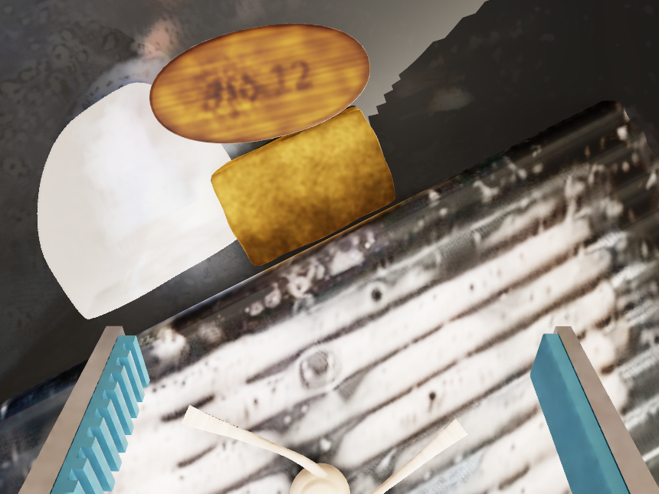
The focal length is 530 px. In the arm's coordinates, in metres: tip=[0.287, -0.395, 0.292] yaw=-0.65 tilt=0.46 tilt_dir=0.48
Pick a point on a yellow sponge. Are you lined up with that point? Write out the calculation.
Yellow sponge: at (304, 210)
Going straight down, the gripper lands at: (265, 189)
Offset right in the image ~ 0.026 m
Offset up in the image ~ -0.014 m
Image right, in the arm's axes = (cos(yaw), sin(yaw)) = (cos(-0.65), sin(-0.65)) = (0.796, -0.605)
Image up, in the arm's axes = (-sin(yaw), cos(yaw)) = (0.605, 0.796)
Move = offset right * image right + offset up * image up = 0.026 * (0.796, -0.605) + (-0.014) * (0.605, 0.796) = (0.012, -0.027) m
Target = tip + move = (0.287, -0.395) + (0.012, -0.027) = (0.299, -0.422) m
Distance to move = sqrt(0.012**2 + (-0.027)**2) = 0.030 m
Lined up (within 0.02 m)? 0.030 >= 0.02, so no
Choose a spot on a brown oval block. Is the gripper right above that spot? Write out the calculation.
Brown oval block: at (224, 83)
Going straight down, the gripper lands at: (265, 189)
Offset right in the image ~ -0.022 m
Offset up in the image ~ 0.066 m
Image right, in the arm's axes = (cos(yaw), sin(yaw)) = (cos(-0.65), sin(-0.65)) = (0.796, -0.605)
Image up, in the arm's axes = (-sin(yaw), cos(yaw)) = (0.605, 0.796)
Move = offset right * image right + offset up * image up = -0.022 * (0.796, -0.605) + 0.066 * (0.605, 0.796) = (0.022, 0.066) m
Target = tip + move = (0.287, -0.395) + (0.022, 0.066) = (0.309, -0.329) m
Distance to move = sqrt(0.022**2 + 0.066**2) = 0.070 m
Lined up (within 0.02 m)? 0.070 >= 0.02, so no
